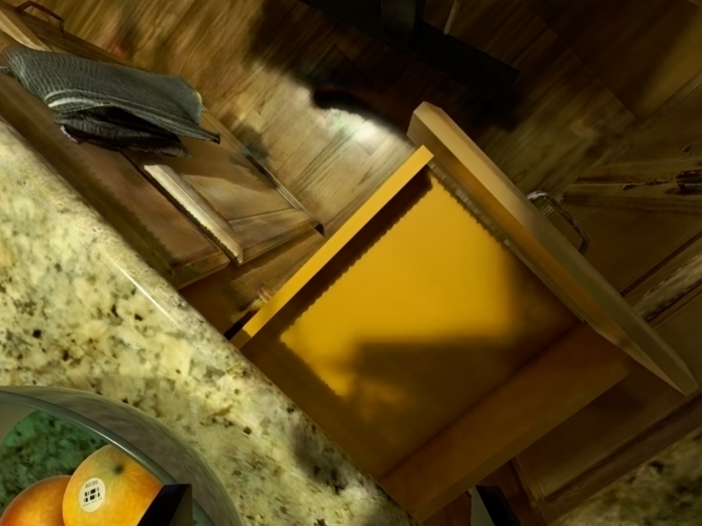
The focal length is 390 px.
How far off is the wooden drawer near column 436, row 383 from whoever took this picture? Report lengths in m. Reply in plain English.
Looking through the camera, the wooden drawer near column 436, row 383 is about 0.453 metres away.

How far off is the hanging dish towel near column 85, row 100 from whoever took this picture? Report lengths in m. Reply in plain English.
Looking through the camera, the hanging dish towel near column 85, row 100 is about 0.387 metres away.

How far off is the surface at column 597, row 514 from whoever took this picture? Report lengths in m. Reply in plain English.
Looking through the camera, the surface at column 597, row 514 is about 0.294 metres away.

